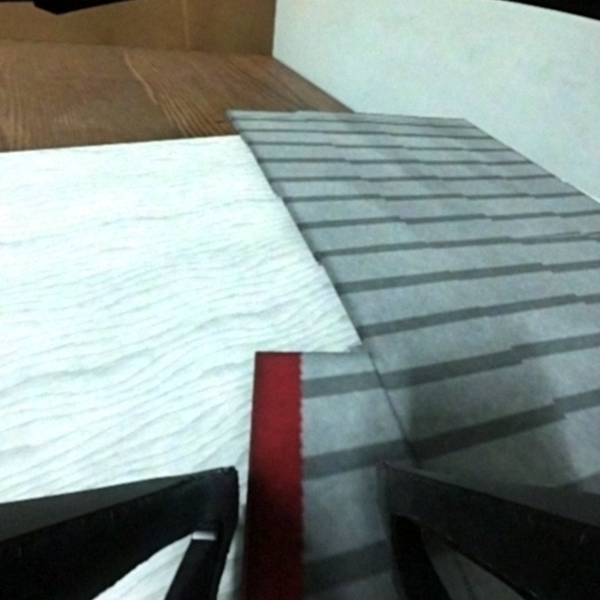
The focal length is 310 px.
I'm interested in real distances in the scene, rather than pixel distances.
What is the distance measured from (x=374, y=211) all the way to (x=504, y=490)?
0.600 ft

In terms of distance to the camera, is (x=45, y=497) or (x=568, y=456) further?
(x=568, y=456)

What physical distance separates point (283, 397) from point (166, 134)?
0.45 meters

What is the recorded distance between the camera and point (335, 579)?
0.245ft

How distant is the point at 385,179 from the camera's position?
0.24m

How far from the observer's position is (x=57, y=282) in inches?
5.10

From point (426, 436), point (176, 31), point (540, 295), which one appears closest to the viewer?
point (426, 436)

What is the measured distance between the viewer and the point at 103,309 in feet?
0.41

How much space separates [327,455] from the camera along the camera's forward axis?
9.5 centimetres

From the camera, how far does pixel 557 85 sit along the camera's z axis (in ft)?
1.20

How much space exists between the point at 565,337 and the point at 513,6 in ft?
1.44

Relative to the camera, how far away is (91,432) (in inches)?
3.67

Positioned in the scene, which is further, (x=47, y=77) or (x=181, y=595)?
(x=47, y=77)

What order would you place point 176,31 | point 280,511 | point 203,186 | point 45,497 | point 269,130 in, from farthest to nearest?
point 176,31 > point 269,130 > point 203,186 > point 280,511 > point 45,497

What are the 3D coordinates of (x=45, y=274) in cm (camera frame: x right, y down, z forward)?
(-10.7, -1.0, 13.2)

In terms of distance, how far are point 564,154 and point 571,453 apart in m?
0.40

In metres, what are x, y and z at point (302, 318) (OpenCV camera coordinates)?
(0.001, 0.009, 0.138)

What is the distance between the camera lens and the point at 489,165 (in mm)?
292

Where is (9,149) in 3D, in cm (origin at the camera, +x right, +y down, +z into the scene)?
(-31.2, -15.9, 34.7)

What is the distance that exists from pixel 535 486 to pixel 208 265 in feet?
0.46

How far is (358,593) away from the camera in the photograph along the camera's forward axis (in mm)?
73

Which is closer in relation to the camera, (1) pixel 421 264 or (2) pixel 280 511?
(2) pixel 280 511

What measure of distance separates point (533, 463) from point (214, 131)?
1.660ft
